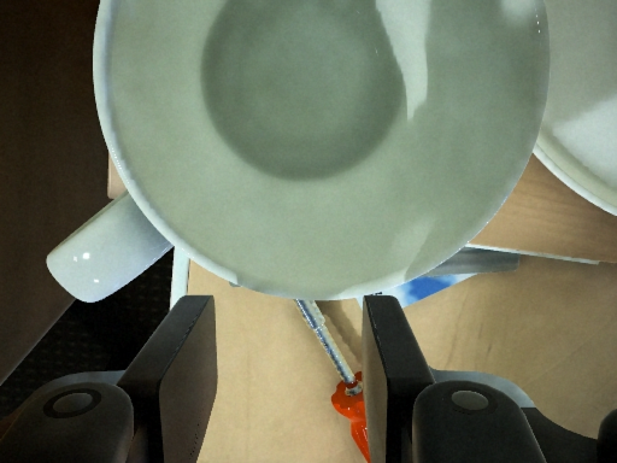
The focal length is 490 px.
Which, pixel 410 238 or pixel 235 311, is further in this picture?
pixel 235 311

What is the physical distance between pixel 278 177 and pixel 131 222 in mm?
84

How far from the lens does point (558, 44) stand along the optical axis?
19.1 centimetres

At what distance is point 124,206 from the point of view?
11.3 cm

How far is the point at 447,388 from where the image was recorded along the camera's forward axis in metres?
0.06

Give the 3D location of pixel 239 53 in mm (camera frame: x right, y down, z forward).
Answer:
(-26, -66, 184)

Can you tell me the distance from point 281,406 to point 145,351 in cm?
23.1

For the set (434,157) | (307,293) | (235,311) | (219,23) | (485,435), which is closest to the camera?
(485,435)

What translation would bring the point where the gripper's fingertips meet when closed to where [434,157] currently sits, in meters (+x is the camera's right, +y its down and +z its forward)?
(0.041, -0.044, 0.042)

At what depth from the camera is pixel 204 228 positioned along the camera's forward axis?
11.8cm

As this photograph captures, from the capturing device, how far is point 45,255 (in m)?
0.35

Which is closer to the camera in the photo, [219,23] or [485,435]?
[485,435]

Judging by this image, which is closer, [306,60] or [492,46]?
[492,46]

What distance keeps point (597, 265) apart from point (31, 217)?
0.34 m

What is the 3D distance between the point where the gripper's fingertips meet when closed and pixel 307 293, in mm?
15

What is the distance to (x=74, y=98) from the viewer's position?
0.36 metres

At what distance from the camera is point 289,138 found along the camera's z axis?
7.68 inches

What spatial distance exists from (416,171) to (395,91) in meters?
0.05

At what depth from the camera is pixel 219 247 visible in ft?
0.38

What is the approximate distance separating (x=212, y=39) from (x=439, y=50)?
80 mm

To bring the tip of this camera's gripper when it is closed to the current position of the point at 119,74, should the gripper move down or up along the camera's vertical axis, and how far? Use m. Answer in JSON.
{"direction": "up", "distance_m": 0.055}

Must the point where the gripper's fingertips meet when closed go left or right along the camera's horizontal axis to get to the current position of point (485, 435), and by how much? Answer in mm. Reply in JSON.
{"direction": "right", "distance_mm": 21}

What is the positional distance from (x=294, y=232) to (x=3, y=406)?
1183mm

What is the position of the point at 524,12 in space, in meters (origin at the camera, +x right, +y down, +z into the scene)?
(0.044, -0.044, 0.099)

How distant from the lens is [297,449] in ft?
0.97

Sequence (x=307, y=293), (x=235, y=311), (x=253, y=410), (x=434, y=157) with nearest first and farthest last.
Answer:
(x=307, y=293)
(x=434, y=157)
(x=235, y=311)
(x=253, y=410)

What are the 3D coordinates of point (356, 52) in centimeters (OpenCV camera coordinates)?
(1.8, -6.8, 18.6)
